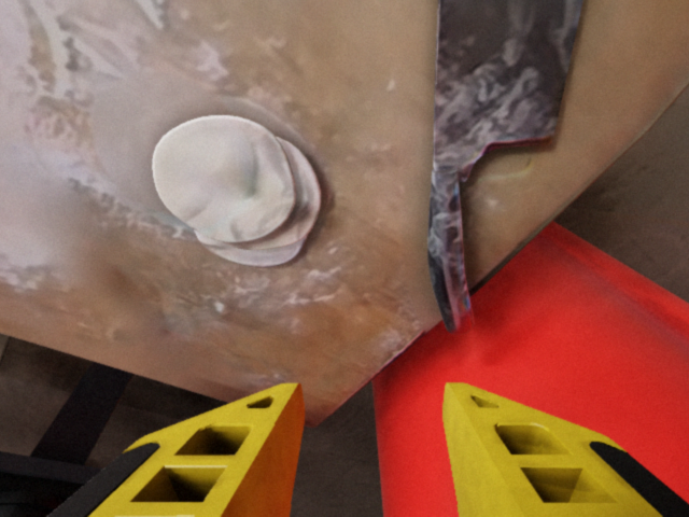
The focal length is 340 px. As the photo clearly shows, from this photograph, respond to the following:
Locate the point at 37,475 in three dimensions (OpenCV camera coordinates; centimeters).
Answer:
(-25.4, 18.0, 30.6)

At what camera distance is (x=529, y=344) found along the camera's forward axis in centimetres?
26.4

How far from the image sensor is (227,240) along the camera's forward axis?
0.198 metres

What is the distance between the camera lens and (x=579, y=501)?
57 millimetres

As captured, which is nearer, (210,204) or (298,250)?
(210,204)

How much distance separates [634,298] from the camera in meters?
0.274

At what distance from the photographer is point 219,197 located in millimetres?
184

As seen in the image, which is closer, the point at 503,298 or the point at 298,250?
the point at 298,250

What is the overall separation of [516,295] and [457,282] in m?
0.134

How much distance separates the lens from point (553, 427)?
67 mm

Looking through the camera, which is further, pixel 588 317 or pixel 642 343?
pixel 588 317

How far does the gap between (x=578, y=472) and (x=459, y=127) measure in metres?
0.160

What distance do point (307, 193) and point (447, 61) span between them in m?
0.094

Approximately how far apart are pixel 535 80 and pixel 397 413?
11.70 inches

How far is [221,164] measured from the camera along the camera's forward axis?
17.4 centimetres

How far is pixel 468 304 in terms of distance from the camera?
228 mm

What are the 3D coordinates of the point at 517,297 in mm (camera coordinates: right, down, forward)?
(161, 37, 307)

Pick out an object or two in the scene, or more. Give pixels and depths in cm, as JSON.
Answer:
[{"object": "dough disc", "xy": [308, 208], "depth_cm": 19.3}, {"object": "black cleaver", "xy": [496, 91], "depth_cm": 16.8}]
